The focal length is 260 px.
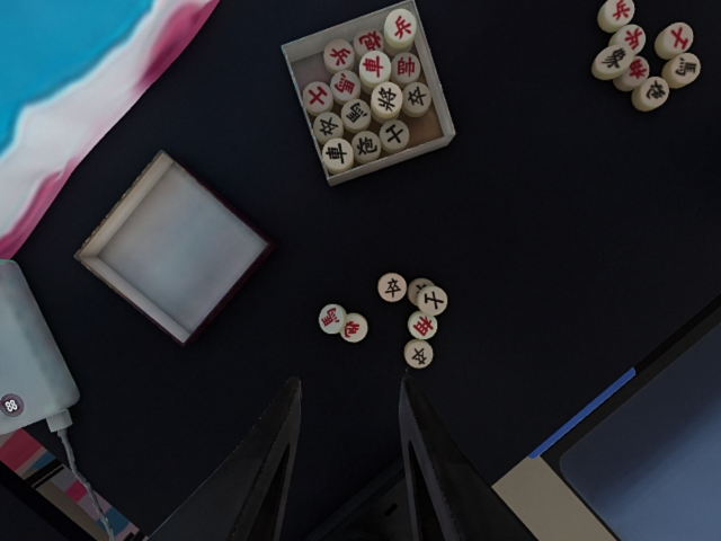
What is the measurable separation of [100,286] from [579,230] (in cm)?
46.2

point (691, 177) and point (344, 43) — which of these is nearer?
point (344, 43)

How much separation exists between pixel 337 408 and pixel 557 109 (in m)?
0.353

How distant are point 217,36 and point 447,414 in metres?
0.417

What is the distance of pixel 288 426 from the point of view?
3.06 inches

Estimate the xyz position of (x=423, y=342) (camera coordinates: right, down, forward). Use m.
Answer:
(0.059, 0.068, 0.246)

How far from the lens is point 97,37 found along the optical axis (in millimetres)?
178

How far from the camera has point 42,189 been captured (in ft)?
0.758

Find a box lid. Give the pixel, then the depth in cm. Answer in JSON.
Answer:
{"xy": [183, 247], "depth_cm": 24.6}

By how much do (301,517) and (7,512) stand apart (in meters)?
0.307

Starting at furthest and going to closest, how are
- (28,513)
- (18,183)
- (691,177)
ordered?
(28,513) → (691,177) → (18,183)

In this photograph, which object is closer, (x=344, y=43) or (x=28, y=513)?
(x=344, y=43)

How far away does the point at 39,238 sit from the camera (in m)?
0.247

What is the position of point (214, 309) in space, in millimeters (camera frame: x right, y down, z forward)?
(-130, 35, 232)

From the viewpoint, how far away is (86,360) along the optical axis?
0.834 ft

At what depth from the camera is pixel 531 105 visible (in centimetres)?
24.2

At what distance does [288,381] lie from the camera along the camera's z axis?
0.091m

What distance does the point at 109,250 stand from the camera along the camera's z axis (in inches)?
9.66
